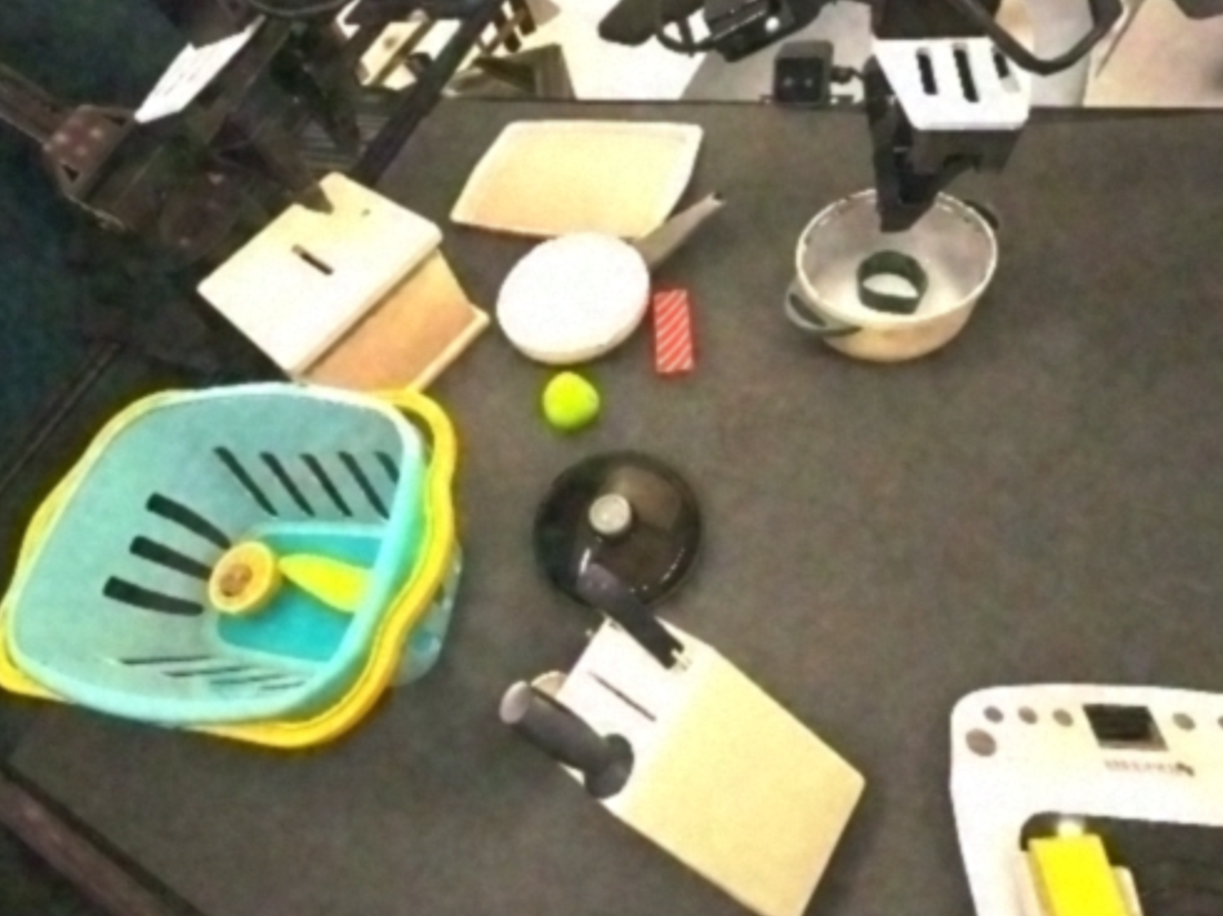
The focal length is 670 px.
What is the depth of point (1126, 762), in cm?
29.2
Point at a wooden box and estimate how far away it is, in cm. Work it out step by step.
Position in the image: (320, 280)
Endpoints: (277, 218), (436, 377)
Apparent size = √((436 - 277)² + (377 - 218)²) = 225 px
Physical size ≈ 18.2 cm
Depth = focal length × physical size / apparent size = 670 × 18.2 / 225 = 54.2 cm
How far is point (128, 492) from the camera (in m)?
0.449
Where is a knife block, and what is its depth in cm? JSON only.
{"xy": [695, 755], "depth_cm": 26.3}
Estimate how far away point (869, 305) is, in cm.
47.5
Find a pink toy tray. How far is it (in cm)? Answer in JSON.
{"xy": [632, 178], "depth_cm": 62.2}
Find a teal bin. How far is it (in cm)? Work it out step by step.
Position in the image: (148, 455)
Endpoints: (35, 515), (456, 589)
Apparent size = √((456 - 35)² + (589 - 515)²) = 427 px
Physical size ≈ 27.0 cm
Depth = focal length × physical size / apparent size = 670 × 27.0 / 427 = 42.4 cm
